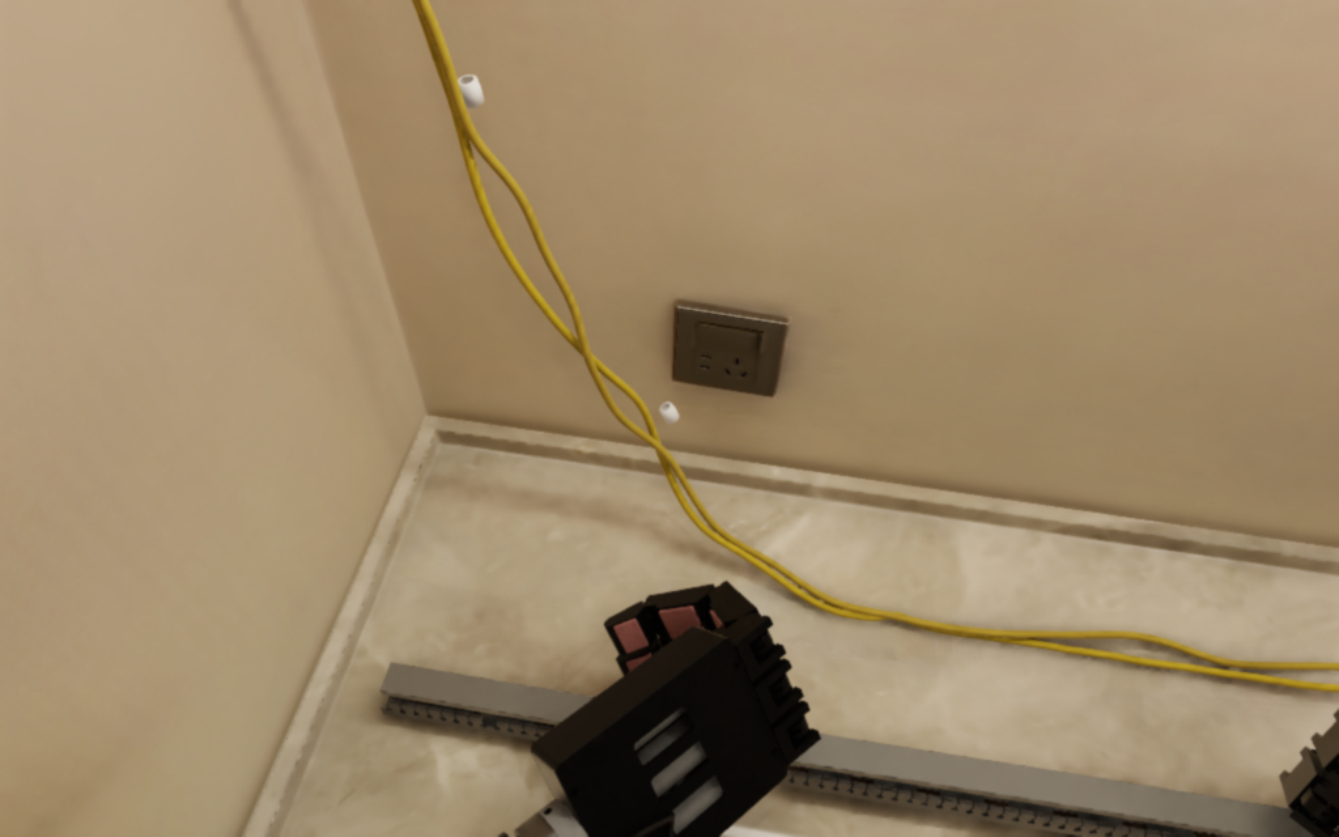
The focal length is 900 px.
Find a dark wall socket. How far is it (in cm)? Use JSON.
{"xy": [713, 355], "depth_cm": 74.7}
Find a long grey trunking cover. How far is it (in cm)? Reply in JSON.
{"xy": [991, 776], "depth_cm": 64.7}
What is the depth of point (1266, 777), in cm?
70.5
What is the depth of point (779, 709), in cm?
57.2
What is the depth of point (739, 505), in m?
0.85
